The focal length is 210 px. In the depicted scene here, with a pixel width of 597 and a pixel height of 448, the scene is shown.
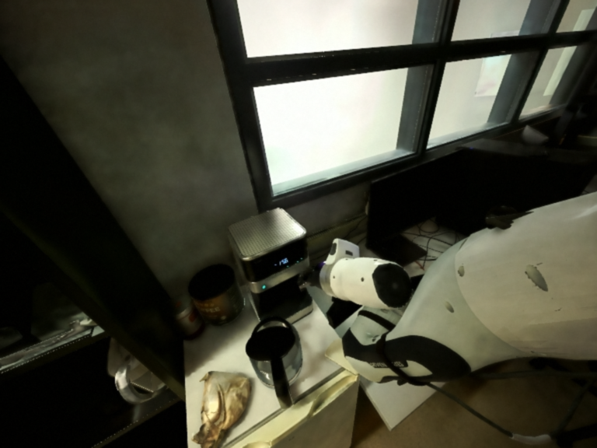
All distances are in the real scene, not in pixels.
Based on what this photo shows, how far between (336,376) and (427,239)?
0.981 meters

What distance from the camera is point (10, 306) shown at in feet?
1.828

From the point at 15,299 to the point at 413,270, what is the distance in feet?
4.741

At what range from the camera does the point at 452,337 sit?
20.4 centimetres

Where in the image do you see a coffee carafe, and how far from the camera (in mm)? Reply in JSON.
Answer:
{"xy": [280, 346], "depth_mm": 499}

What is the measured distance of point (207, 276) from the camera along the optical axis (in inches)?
30.71

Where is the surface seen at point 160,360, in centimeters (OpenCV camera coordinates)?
(-37.8, 37.4, 58.2)

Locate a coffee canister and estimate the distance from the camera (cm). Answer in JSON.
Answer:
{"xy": [221, 306], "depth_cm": 73.8}

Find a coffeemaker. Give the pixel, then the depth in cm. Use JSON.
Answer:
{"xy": [269, 272], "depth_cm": 59.2}

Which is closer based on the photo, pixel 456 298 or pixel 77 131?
pixel 456 298

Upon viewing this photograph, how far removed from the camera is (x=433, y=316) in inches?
8.52

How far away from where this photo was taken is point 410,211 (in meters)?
0.998

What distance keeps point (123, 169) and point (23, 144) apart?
0.685 feet

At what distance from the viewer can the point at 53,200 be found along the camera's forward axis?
410 mm

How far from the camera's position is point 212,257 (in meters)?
0.862

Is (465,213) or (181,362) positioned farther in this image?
(465,213)

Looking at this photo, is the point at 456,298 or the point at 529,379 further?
the point at 529,379

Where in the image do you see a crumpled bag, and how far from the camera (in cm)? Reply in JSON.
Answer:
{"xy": [220, 397], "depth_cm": 56.2}

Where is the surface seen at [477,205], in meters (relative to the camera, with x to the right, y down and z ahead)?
(0.963, -0.098, 1.141)

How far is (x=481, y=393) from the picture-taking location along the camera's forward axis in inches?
46.95

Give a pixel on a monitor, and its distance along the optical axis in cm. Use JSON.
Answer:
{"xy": [410, 189], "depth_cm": 92.1}

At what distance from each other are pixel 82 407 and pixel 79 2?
1.141m
